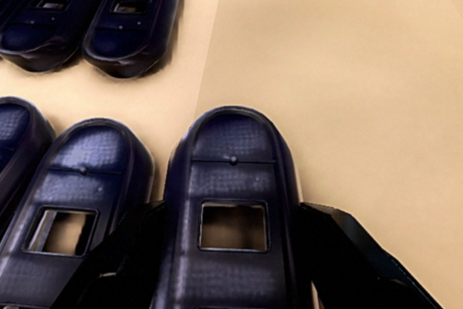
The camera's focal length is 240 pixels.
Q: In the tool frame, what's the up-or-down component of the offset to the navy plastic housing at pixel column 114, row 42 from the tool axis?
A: Up by 2.8 inches
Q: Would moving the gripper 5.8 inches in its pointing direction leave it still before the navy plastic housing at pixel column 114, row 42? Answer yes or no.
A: No
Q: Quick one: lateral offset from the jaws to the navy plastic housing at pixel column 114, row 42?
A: Left by 2.9 inches
